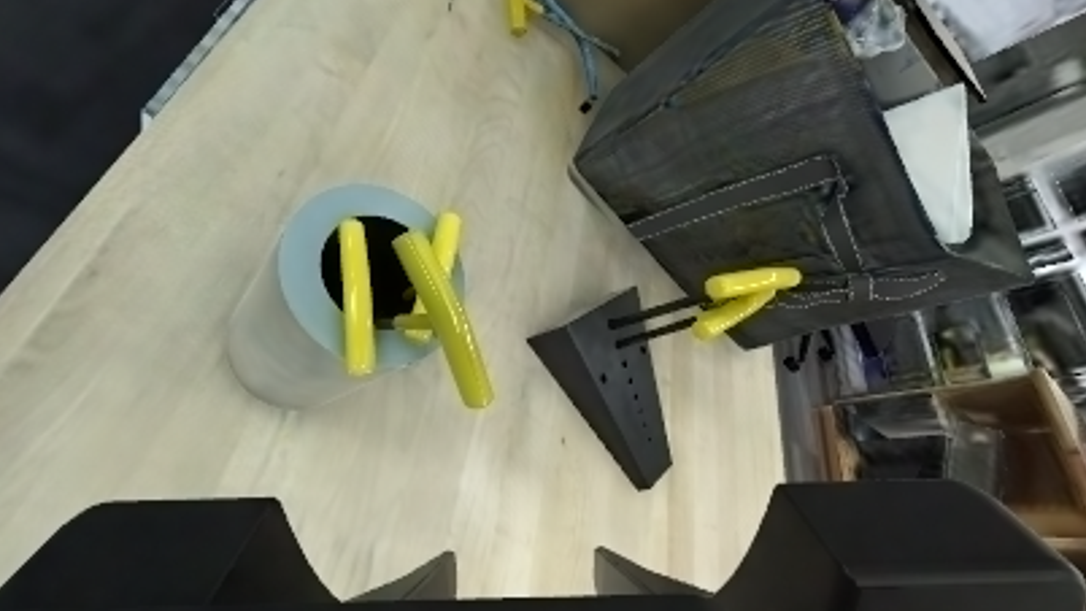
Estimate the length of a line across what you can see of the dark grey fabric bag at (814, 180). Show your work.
Physical size ~ 41.4 cm
Edge pixels: (688, 21), (918, 309)
Apparent size = sqrt((918 - 688)**2 + (309 - 21)**2) = 369 px
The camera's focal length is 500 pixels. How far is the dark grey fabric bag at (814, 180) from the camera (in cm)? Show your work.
Depth = focal length * physical size / apparent size = 500 * 41.4 / 369 = 56.1 cm
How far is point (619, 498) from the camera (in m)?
0.501
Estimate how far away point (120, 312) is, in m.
0.318
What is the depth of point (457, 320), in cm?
19.6
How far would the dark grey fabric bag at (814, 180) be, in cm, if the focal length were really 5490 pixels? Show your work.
Depth = focal length * physical size / apparent size = 5490 * 41.4 / 369 = 616.0 cm
